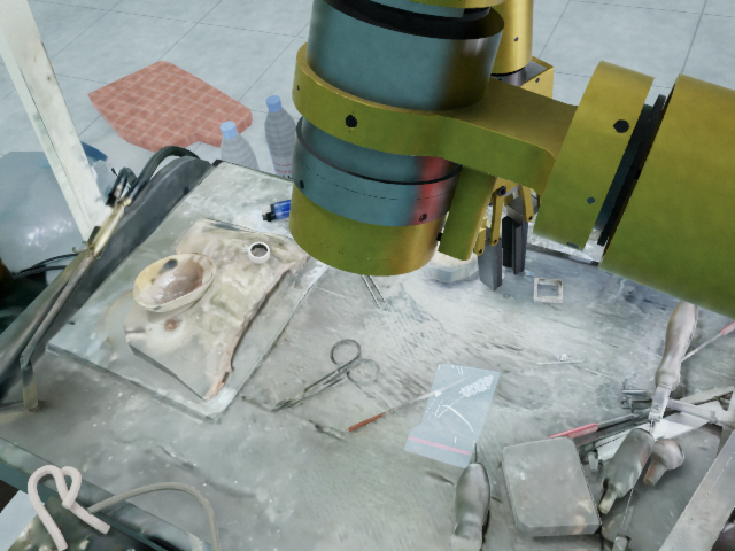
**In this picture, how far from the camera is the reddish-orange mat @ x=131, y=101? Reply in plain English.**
Around 2342 mm.

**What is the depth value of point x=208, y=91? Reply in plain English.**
Estimated at 2322 mm.

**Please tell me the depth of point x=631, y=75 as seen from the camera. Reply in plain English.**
About 289 mm.

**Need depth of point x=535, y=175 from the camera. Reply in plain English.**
I'd estimate 297 mm.

